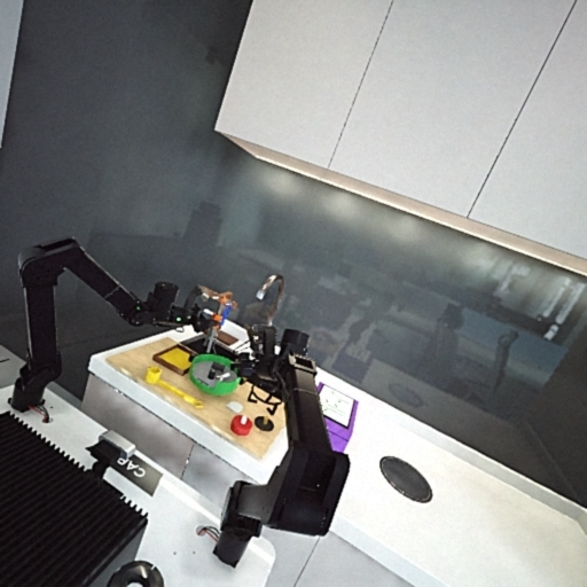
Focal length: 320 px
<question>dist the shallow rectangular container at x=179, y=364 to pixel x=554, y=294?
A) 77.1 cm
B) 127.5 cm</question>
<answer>B)</answer>
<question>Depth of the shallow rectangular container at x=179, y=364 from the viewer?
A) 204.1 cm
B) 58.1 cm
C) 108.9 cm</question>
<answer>C)</answer>
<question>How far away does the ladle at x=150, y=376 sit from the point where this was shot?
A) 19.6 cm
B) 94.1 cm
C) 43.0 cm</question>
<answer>B)</answer>
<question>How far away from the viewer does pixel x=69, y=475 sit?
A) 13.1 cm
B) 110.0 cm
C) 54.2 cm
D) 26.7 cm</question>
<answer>C)</answer>
